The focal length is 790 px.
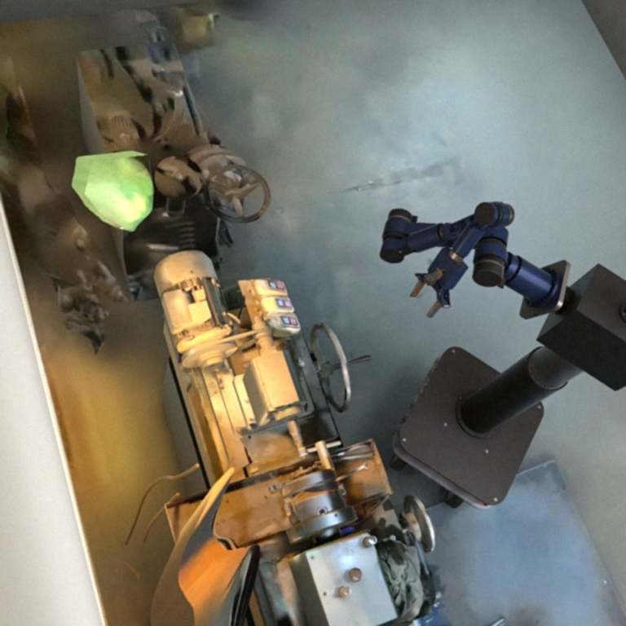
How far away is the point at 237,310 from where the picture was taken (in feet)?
8.637

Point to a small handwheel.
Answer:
(418,517)

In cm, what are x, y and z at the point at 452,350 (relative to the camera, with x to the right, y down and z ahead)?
(58.2, 15.4, 329.4)

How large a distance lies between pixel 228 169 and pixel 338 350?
2.764 feet

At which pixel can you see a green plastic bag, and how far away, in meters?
(114,186), 2.675 meters

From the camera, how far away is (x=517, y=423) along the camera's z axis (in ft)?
10.590

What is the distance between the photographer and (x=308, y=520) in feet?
6.831

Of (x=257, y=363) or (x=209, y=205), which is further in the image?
(x=209, y=205)

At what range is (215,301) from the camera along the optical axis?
2354mm

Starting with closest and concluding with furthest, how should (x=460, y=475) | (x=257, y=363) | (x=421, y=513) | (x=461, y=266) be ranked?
(x=461, y=266) < (x=257, y=363) < (x=421, y=513) < (x=460, y=475)

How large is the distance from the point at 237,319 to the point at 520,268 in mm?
827

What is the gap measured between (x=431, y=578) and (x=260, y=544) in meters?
0.550

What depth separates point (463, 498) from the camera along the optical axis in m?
3.156

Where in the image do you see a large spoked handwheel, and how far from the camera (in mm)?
(325,383), 2736 mm

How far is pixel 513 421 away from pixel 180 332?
157.0 cm

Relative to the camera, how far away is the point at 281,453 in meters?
2.440

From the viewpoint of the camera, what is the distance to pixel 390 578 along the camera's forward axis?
226.6 cm

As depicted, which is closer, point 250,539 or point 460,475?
point 250,539

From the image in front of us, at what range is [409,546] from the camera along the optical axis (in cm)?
235.6

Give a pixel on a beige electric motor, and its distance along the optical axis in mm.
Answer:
(203, 348), 2275 mm

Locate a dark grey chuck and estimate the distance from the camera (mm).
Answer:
(311,491), 2117 mm

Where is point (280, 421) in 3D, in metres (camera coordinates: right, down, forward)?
(-0.092, 0.308, 2.256)
